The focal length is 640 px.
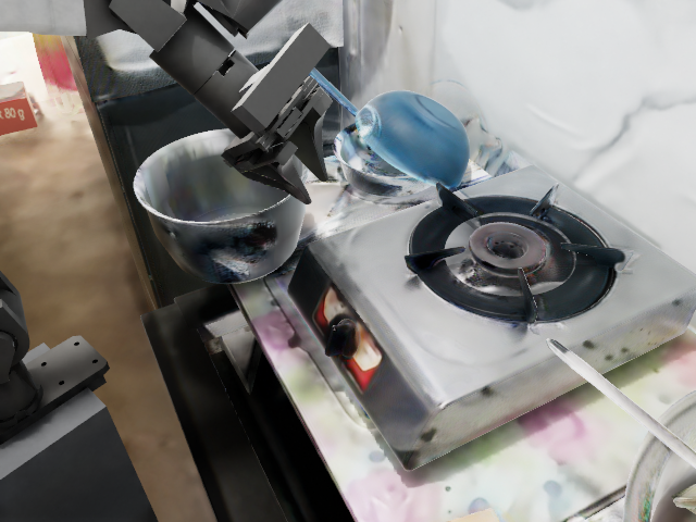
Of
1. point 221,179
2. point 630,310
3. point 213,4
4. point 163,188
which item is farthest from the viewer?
point 221,179

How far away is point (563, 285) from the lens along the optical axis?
0.657 m

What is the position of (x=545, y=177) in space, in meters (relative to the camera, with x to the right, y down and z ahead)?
(0.253, -0.107, 0.815)

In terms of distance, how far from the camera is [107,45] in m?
1.046

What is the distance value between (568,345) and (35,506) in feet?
1.856

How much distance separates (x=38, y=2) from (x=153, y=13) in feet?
0.259

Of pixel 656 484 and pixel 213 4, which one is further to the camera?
pixel 213 4

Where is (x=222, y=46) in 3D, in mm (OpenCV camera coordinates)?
(-106, -182, 539)

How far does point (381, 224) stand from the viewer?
0.751m

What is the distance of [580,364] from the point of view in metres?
0.503

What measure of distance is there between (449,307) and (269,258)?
0.256 metres

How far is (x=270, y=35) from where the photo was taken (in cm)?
117.1

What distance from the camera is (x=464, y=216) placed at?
75.5 centimetres

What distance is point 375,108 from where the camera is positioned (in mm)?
916

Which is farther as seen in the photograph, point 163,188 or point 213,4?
point 163,188

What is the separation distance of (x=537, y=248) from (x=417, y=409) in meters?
0.241

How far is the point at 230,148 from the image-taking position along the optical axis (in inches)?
23.19
